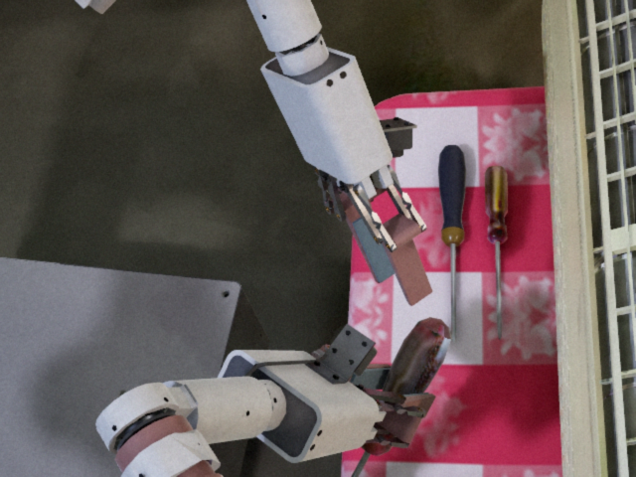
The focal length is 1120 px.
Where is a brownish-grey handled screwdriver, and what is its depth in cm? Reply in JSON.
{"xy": [406, 376], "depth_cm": 89.1}
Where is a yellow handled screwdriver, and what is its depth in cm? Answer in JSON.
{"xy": [493, 173], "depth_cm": 113.4}
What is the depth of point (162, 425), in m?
0.614
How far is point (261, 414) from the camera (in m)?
0.708
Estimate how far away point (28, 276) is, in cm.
163.2
